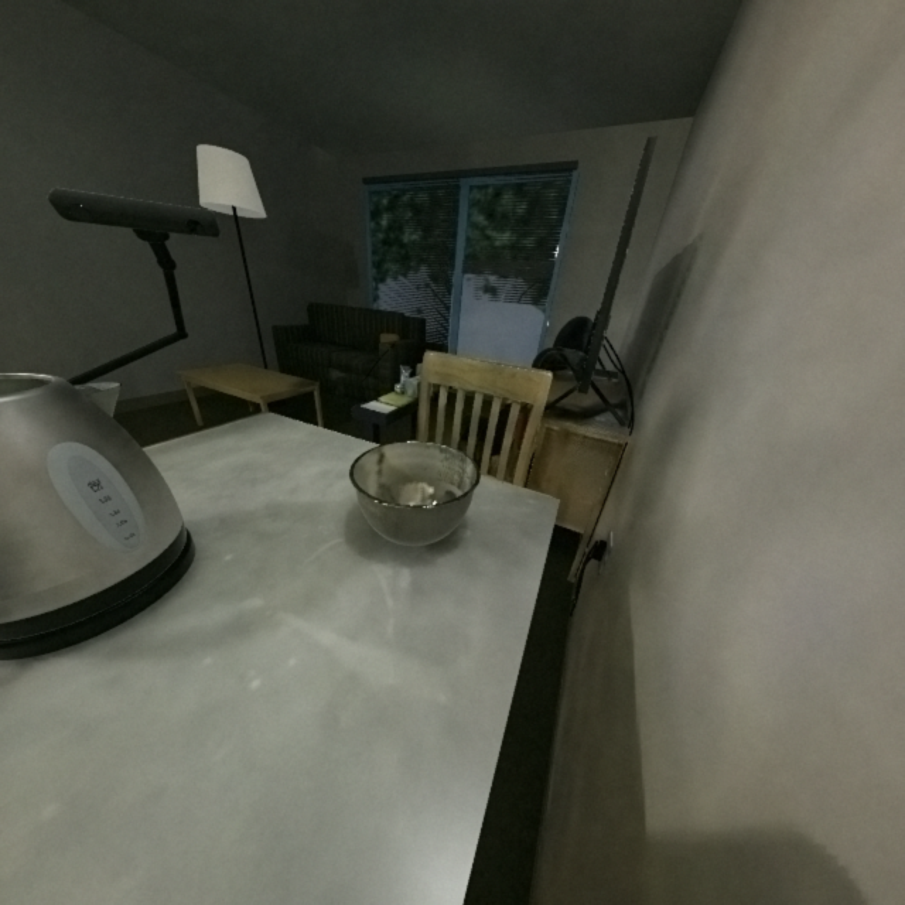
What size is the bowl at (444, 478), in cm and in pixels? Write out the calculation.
Physical span ≈ 13.8 cm
Opposite edges: (356, 493), (473, 493)
Span in pixels = 473 − 356 = 117 px
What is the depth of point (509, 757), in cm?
78.2
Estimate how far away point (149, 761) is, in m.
0.205
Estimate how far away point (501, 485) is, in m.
0.553
